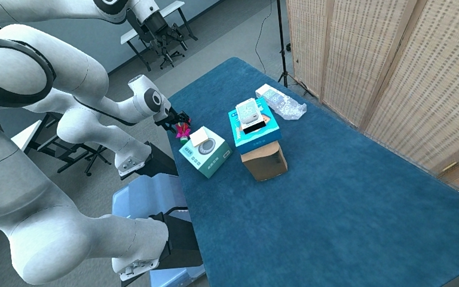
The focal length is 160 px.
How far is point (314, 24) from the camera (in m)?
1.189
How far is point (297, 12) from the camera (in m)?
1.279
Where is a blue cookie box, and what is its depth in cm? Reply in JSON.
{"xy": [269, 133], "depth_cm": 45.8}
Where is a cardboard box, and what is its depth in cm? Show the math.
Position in the image: (275, 164)
Endpoints: (248, 169), (283, 155)
Apparent size = √((283 - 248)² + (169 - 155)²) = 38 px
Actual size ≈ 12.1 cm
Depth = focal length × actual size / apparent size = 160 × 12.1 / 38 = 50.9 cm
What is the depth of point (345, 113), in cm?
132.7
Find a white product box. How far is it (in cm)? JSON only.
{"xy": [252, 125], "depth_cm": 46.4}
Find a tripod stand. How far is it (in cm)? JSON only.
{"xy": [284, 73], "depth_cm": 140.4}
